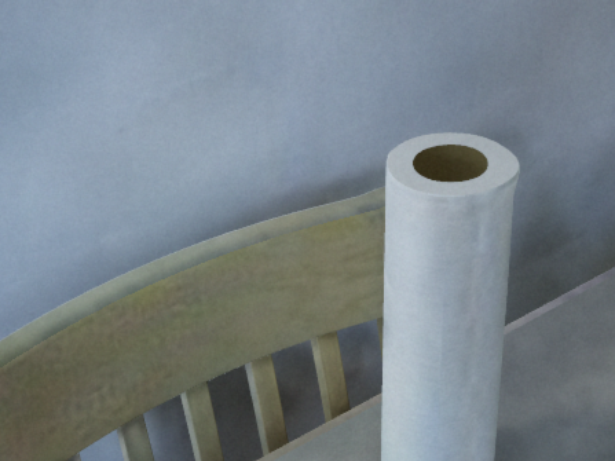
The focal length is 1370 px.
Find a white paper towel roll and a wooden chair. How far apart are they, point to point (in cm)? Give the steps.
White paper towel roll: pixel (453, 442), depth ≈ 95.2 cm
Wooden chair: pixel (176, 306), depth ≈ 104.0 cm
Gap in the image plane ≈ 22.0 cm
Depth gap = 104.0 - 95.2 = 8.8 cm
Straight-line distance = √(gap in the image plane² + depth gap²) = √(22.0² + 8.8²) = 23.7 cm
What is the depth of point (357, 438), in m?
1.080
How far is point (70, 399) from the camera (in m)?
0.994
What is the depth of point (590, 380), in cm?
113.0
